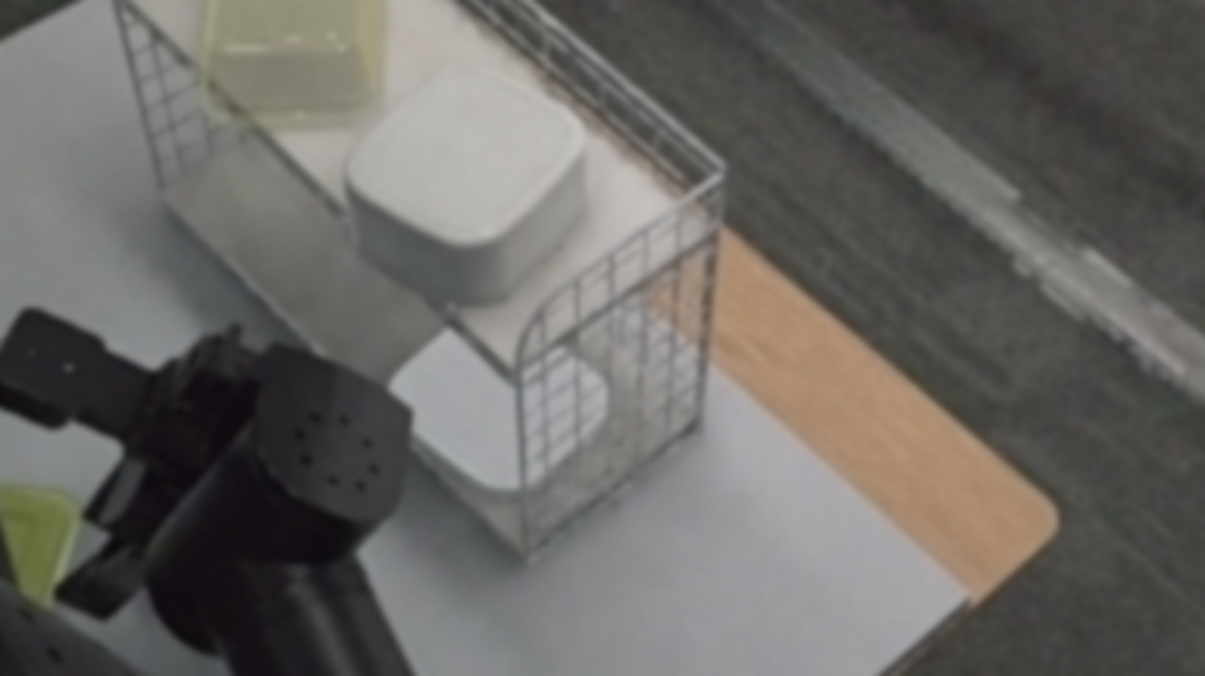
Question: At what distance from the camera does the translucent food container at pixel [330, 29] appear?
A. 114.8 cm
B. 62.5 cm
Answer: A

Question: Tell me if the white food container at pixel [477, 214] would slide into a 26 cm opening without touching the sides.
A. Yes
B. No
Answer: A

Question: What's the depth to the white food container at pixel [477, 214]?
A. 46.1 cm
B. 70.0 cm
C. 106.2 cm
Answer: C

